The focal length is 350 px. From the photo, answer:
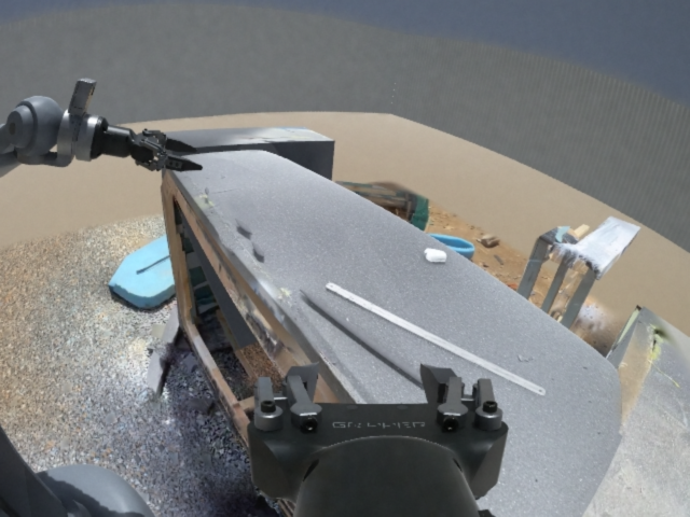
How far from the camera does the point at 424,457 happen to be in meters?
0.07

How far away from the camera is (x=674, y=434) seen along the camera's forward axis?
270mm

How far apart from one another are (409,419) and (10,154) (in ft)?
2.16

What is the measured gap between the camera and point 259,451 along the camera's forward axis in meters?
0.10

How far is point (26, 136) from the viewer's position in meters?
0.34

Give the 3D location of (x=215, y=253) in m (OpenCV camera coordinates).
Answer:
(-0.252, -0.009, 0.652)

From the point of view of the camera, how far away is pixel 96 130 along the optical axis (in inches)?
16.20

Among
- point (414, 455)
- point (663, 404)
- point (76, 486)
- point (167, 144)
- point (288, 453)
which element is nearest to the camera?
point (414, 455)

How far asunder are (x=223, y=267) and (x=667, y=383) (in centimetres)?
77.7

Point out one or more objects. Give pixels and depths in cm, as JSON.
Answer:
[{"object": "long flat whitish strip", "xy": [506, 373], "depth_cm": 36.0}, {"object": "long thin grey rod", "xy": [316, 303], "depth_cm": 42.1}]

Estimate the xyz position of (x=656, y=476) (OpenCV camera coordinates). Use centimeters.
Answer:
(34.5, 24.2, 22.7)

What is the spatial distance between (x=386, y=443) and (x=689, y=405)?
0.57 m

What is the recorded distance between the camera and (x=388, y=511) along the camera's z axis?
0.175 ft

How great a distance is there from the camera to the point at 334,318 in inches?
15.90

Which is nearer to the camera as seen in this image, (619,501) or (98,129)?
(619,501)

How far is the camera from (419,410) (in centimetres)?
12.6

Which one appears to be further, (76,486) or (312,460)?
(76,486)

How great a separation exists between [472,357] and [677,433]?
326mm
